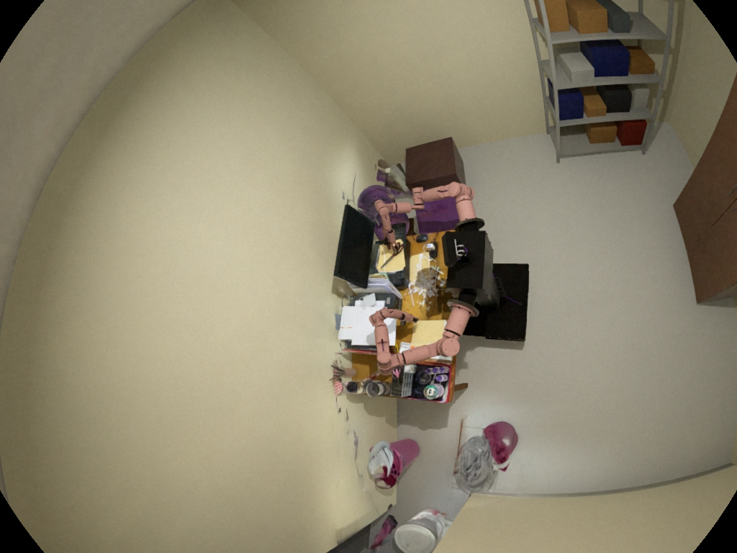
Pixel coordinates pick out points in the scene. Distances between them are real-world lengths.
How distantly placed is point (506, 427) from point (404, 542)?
1.262 m

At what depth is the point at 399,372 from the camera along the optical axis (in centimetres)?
165.1

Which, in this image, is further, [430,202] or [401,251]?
[430,202]

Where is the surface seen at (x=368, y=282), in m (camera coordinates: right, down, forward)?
(0.002, 0.040, 1.921)

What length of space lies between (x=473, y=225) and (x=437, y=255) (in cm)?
51.1

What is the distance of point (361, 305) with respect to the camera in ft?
6.372

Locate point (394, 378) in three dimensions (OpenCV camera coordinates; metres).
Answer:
(0.155, 0.602, 1.662)

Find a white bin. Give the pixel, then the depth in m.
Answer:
[432,523], 1.724 m

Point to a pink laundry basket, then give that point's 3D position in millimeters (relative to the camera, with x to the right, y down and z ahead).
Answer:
(402, 455), at (259, 1355, 1933)

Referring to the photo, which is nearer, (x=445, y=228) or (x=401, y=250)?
(x=401, y=250)

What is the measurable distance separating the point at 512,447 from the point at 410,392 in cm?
107.6

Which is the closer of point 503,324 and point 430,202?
point 503,324

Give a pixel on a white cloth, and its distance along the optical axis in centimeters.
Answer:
(379, 457), 180.8 centimeters

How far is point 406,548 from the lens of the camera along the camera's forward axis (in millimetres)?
1628

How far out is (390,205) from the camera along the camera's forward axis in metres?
1.674

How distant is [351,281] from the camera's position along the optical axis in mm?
1766

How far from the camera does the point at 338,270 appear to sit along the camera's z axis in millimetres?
1691

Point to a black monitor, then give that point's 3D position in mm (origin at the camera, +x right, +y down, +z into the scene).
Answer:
(354,235), at (-88, -259, 1827)

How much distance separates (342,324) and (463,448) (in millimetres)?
1455

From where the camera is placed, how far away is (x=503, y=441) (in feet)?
6.124

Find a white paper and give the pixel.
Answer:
(347,327)

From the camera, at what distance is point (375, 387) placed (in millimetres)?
1688
